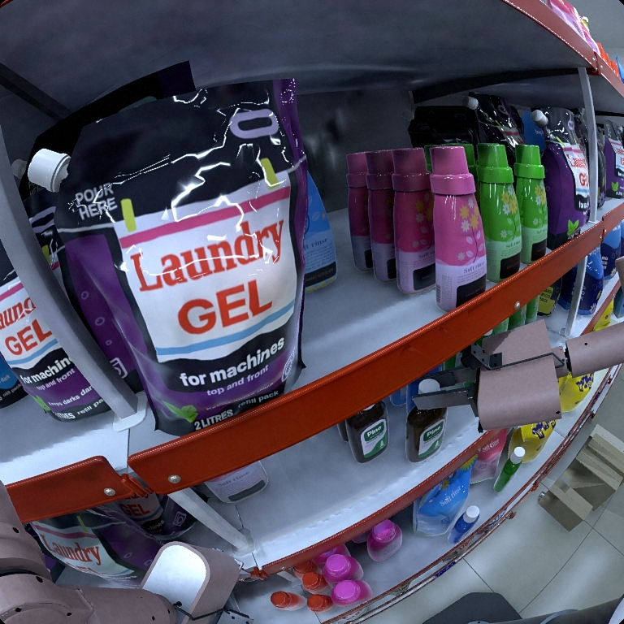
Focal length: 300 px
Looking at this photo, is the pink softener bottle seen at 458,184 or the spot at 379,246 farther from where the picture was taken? The spot at 379,246
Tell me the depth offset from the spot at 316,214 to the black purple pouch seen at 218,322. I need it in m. -0.206 meters
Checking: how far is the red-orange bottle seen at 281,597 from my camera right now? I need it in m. 0.410 meters
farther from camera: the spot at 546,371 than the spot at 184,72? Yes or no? Yes
